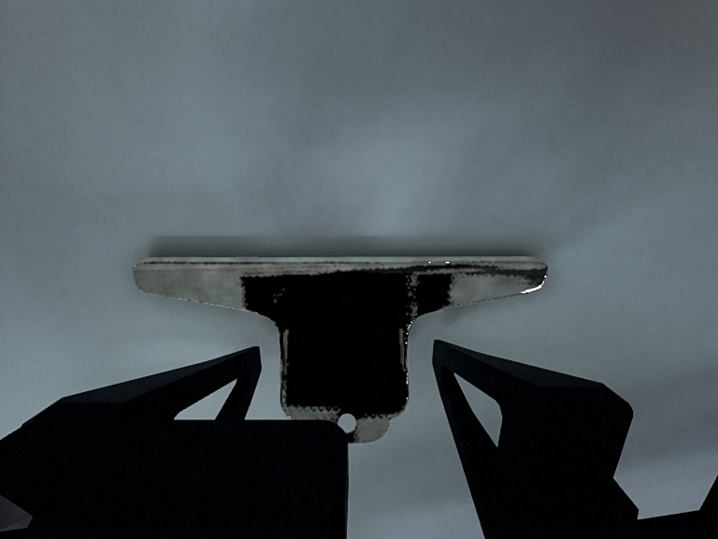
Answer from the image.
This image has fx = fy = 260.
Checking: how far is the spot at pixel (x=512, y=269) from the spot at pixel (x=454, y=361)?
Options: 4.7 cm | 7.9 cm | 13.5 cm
4.7 cm
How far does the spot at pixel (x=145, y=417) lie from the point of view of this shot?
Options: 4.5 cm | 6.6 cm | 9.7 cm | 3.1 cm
6.6 cm
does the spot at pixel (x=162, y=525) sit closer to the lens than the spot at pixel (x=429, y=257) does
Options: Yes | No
Yes
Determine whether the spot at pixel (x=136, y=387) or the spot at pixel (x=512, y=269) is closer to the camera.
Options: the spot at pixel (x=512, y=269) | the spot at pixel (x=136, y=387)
the spot at pixel (x=136, y=387)
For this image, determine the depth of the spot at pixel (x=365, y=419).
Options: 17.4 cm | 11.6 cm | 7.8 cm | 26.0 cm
11.6 cm
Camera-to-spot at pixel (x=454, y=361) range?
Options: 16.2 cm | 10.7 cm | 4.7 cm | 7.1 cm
10.7 cm
